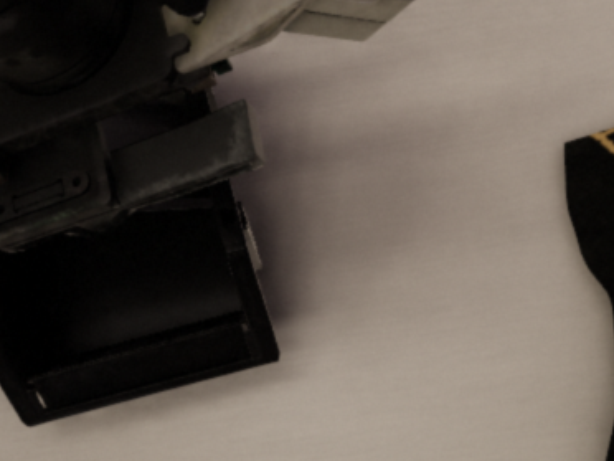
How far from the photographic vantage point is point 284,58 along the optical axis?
1.378 ft

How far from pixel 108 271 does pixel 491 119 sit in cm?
21.2

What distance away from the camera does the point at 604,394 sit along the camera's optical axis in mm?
371

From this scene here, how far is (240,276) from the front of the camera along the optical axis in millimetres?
315

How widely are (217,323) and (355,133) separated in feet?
0.404

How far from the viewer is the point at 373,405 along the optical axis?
0.371 meters

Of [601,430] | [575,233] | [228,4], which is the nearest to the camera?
[228,4]

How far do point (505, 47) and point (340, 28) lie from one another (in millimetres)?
204

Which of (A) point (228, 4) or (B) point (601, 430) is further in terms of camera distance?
(B) point (601, 430)

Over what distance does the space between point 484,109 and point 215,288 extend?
16.6cm

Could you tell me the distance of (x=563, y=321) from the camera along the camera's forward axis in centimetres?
38.0

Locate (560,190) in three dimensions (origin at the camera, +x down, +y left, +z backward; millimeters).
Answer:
(-20, -123, -397)

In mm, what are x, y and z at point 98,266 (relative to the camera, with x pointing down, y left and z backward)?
(19, 108, -387)

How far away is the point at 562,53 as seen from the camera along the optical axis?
41.7 centimetres

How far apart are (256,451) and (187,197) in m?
0.128

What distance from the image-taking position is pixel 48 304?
0.383 m

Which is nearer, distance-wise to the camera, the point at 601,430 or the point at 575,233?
the point at 601,430

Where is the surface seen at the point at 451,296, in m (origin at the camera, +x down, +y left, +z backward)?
(0.032, -0.069, -0.384)

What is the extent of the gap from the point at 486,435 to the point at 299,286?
0.109 meters

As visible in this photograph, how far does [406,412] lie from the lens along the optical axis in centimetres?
37.0

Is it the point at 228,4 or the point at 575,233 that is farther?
the point at 575,233

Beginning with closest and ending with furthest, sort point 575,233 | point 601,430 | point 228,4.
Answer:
1. point 228,4
2. point 601,430
3. point 575,233

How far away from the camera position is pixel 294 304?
384 millimetres
